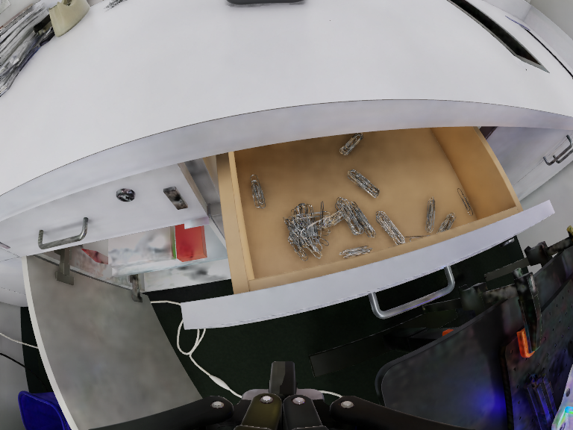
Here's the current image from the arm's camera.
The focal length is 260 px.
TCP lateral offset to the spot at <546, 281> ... right 14.9 in
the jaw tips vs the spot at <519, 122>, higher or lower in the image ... lower
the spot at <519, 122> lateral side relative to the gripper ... right
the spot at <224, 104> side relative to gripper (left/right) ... left
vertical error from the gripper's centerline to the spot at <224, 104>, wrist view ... up 6.7 in
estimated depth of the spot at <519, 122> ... 8.7 in
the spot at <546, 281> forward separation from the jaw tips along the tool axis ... 3.9 in
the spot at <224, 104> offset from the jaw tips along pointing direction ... 0.7 in
